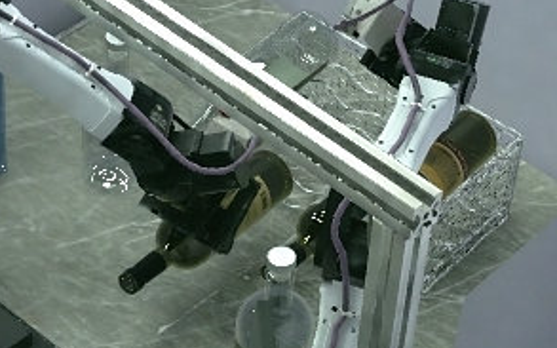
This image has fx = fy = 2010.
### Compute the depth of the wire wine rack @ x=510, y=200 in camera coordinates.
8.8 ft.

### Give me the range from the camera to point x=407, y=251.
4.5 ft.

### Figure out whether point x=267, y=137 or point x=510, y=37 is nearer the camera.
Point x=267, y=137.

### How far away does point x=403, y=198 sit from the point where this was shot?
4.4 ft.

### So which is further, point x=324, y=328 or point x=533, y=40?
Point x=533, y=40.

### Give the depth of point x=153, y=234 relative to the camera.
8.6 ft.

